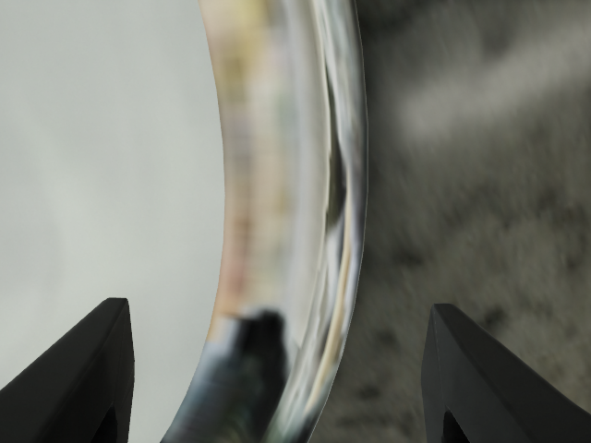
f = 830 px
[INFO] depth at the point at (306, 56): 12.1 cm.
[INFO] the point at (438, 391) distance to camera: 10.9 cm.
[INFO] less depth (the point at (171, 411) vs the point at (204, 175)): The point at (204, 175).
